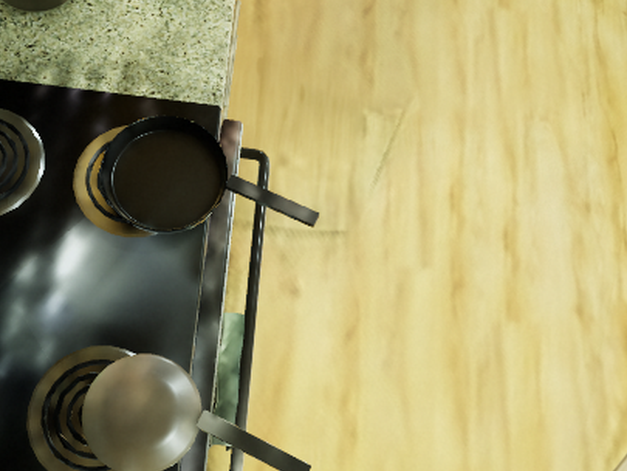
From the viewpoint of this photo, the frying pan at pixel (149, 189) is 1.13 m away.
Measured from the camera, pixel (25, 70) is 1.22 m away.
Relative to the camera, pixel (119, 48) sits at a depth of 1.26 m.
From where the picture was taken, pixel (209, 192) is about 1.14 m away.
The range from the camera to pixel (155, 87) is 1.25 m.
